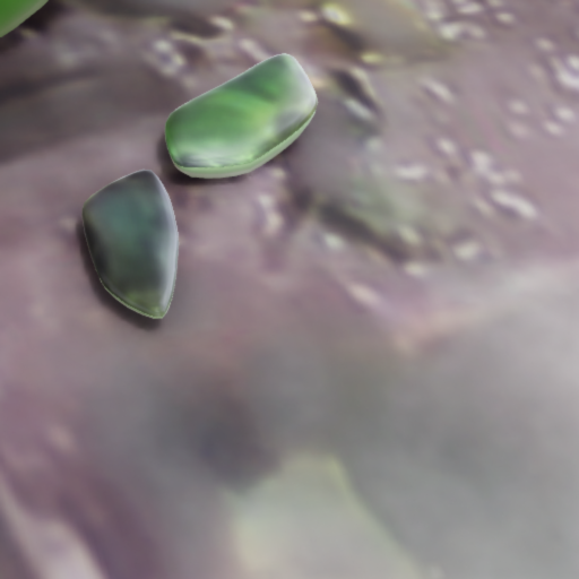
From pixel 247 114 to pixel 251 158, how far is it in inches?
0.49

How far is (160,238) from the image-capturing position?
0.509 m

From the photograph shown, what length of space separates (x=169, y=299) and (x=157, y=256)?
0.042ft

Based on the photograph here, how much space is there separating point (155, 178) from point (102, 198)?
0.016 m

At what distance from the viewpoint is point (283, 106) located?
542 mm

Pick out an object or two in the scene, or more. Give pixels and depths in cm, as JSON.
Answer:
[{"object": "pepper scrap", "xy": [138, 253], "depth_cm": 50.3}]

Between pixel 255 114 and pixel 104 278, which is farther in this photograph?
pixel 255 114

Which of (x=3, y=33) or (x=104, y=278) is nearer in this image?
(x=104, y=278)

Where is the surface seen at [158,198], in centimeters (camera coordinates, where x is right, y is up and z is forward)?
(-3.2, 2.3, 51.8)

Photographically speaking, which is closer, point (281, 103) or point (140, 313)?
point (140, 313)

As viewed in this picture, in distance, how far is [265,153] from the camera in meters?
0.536

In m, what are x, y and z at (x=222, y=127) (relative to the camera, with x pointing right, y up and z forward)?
(-0.017, 0.041, 0.534)

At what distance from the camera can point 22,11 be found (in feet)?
1.799

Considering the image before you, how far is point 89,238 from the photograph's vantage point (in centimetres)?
50.8

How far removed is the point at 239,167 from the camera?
21.00 inches

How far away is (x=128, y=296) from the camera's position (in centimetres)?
49.5

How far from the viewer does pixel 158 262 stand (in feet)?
1.649
